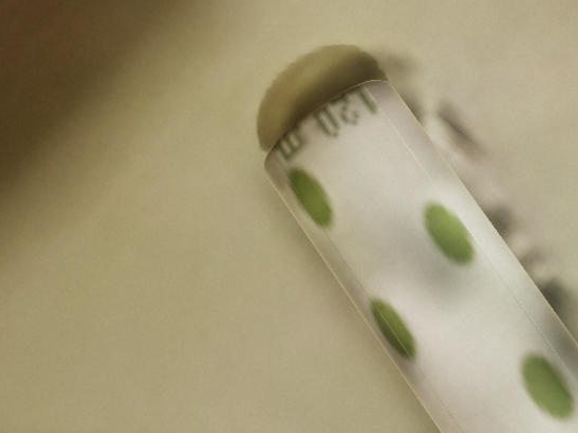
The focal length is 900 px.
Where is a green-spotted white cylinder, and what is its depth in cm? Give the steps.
Location: (415, 271)
Edges: (375, 336), (505, 243)
Size in pixels = sqrt((505 - 375)**2 + (336 - 243)**2) = 160 px
Actual size ~ 3.6 cm
Depth = focal length * actual size / size in pixels = 900 * 3.6 / 160 = 20.2 cm
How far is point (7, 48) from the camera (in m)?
0.24
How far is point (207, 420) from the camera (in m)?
0.23
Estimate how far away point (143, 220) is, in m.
0.23
